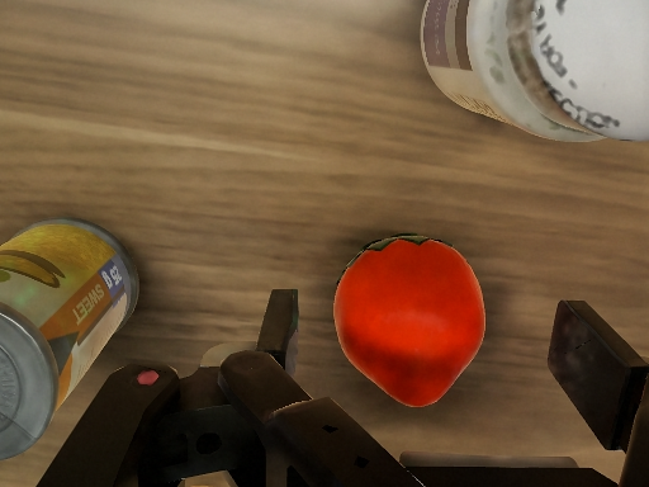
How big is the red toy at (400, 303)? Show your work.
True size ≈ 4.2 cm
Endpoints: (350, 261), (470, 361)
Size in pixels = √((470 − 350)² + (361 − 261)²) = 156 px
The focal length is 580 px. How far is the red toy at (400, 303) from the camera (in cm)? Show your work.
Depth = focal length × true size ÷ size in pixels = 580 × 4.2 ÷ 156 = 15.6 cm
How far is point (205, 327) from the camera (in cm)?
19.7
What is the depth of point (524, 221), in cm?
18.6
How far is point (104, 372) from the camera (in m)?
0.202
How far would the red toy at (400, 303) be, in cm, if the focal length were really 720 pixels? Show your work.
Depth = focal length × true size ÷ size in pixels = 720 × 4.2 ÷ 156 = 19.4 cm
